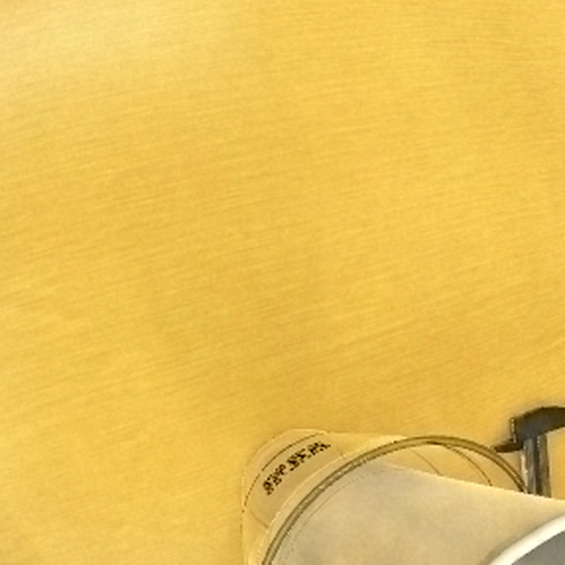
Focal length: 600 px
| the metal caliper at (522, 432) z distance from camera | 28 cm |
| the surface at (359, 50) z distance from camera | 26 cm |
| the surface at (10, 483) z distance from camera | 22 cm |
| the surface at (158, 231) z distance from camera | 23 cm |
